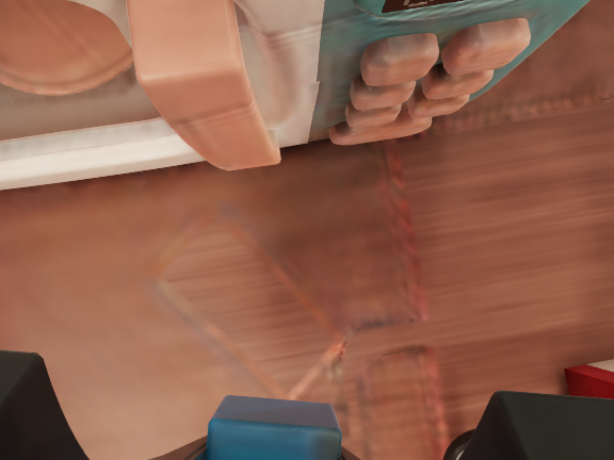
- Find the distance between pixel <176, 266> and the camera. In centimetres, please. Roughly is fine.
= 22
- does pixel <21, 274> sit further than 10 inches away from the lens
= no
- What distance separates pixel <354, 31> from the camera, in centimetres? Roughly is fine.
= 12
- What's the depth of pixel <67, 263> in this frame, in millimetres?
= 222
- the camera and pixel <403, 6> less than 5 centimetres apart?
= no
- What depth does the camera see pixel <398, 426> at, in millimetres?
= 223
